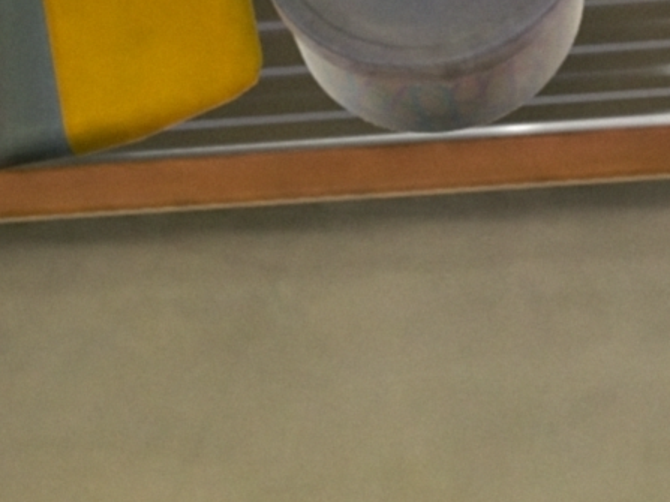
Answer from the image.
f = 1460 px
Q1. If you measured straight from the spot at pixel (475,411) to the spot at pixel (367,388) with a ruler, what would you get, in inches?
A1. ~0.8 inches

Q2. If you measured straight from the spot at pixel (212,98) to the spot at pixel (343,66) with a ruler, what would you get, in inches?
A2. ~1.5 inches

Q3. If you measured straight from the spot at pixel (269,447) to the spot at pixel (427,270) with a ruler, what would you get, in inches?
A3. ~1.8 inches

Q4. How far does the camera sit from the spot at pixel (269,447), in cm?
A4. ~28.4 centimeters

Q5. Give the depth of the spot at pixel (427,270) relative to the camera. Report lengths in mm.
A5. ~292 millimeters

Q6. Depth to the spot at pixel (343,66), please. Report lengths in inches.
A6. ~10.0 inches

